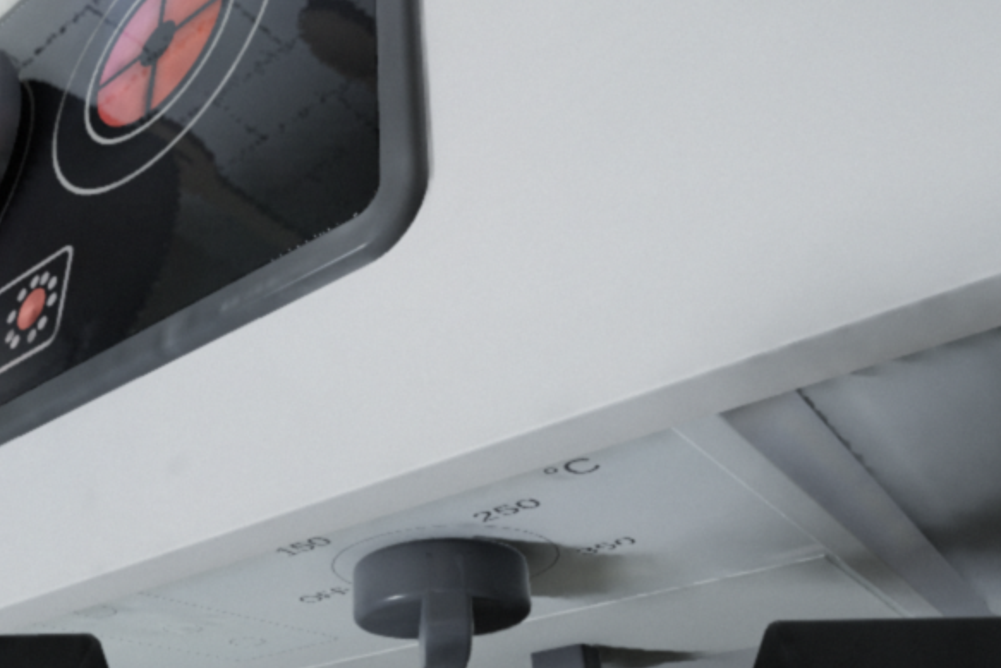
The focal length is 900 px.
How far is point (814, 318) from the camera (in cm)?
10.4
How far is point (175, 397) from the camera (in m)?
0.18
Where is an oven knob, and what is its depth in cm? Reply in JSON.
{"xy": [471, 581], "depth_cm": 18.2}
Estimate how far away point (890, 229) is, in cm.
10.3
